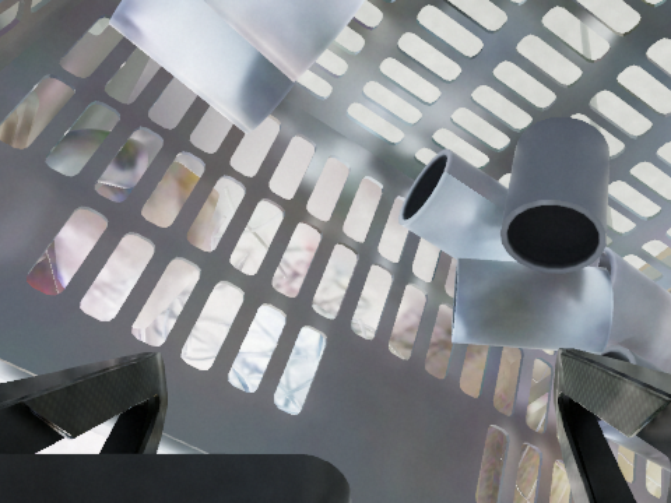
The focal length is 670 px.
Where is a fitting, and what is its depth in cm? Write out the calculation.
Location: (534, 316)
Opposite edges: (452, 300), (612, 311)
Apparent size = √((612 - 452)² + (311 - 300)²) = 160 px
Physical size ≈ 6.6 cm
Depth = focal length · physical size / apparent size = 670 · 6.6 / 160 = 27.6 cm
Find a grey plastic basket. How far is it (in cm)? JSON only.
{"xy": [386, 456], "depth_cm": 26.5}
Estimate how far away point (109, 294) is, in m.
1.12
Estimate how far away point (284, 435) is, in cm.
24.8
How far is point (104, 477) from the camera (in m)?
0.07
